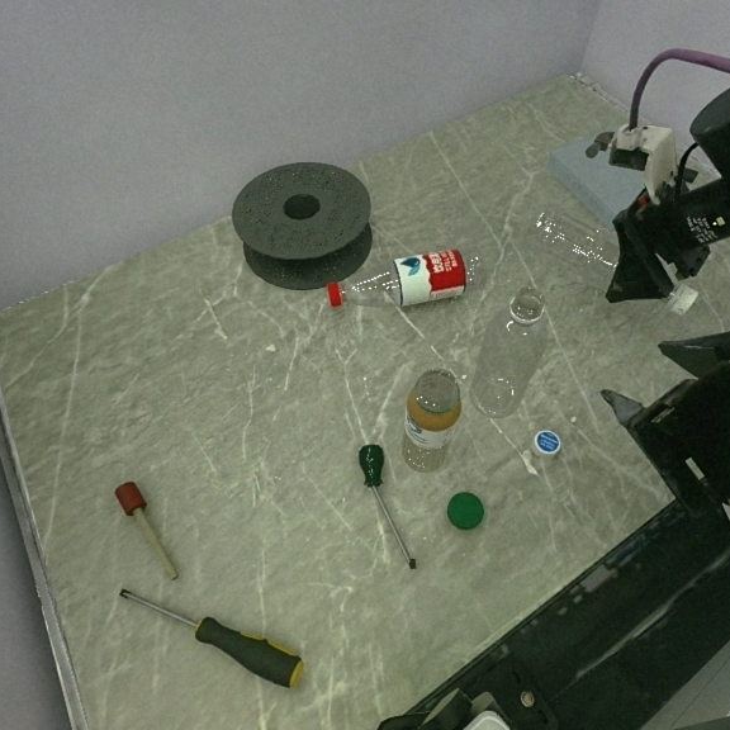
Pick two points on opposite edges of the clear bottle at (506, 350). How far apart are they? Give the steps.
Physical span: about 6.3 cm
Edges: (482, 339), (538, 365)
Apparent span = sqrt((538 - 482)^2 + (365 - 339)^2) = 62 px
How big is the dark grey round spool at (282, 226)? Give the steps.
Physical span: about 20.8 cm
Edges: (233, 226), (370, 226)
Apparent span = 370 - 233 = 137 px
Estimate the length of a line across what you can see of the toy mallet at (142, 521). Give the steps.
Physical span: about 12.0 cm
Edges: (122, 484), (175, 579)
Apparent span = sqrt((175 - 122)^2 + (579 - 484)^2) = 109 px
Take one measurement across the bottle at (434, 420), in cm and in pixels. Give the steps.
Physical span: about 4.9 cm
Edges: (405, 417), (457, 423)
Apparent span = sqrt((457 - 405)^2 + (423 - 417)^2) = 52 px
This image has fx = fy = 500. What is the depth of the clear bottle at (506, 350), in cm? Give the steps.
Distance = focal length * physical span / apparent span = 500 * 6.3 / 62 = 50.8 cm
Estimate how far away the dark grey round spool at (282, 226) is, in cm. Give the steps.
Distance = focal length * physical span / apparent span = 500 * 20.8 / 137 = 75.9 cm
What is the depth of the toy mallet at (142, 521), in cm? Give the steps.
Distance = focal length * physical span / apparent span = 500 * 12.0 / 109 = 55.0 cm
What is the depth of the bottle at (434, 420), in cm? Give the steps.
Distance = focal length * physical span / apparent span = 500 * 4.9 / 52 = 47.1 cm
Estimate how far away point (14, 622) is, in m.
0.490
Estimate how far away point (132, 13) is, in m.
0.563
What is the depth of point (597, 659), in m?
0.477
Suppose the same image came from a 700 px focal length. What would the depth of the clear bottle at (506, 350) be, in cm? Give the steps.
Distance = focal length * physical span / apparent span = 700 * 6.3 / 62 = 71.1 cm
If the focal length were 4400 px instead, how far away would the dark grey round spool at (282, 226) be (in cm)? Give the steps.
Distance = focal length * physical span / apparent span = 4400 * 20.8 / 137 = 668.0 cm
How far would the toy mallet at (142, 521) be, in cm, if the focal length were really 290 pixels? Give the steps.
Distance = focal length * physical span / apparent span = 290 * 12.0 / 109 = 31.9 cm
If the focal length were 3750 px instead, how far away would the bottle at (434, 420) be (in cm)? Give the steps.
Distance = focal length * physical span / apparent span = 3750 * 4.9 / 52 = 353.4 cm
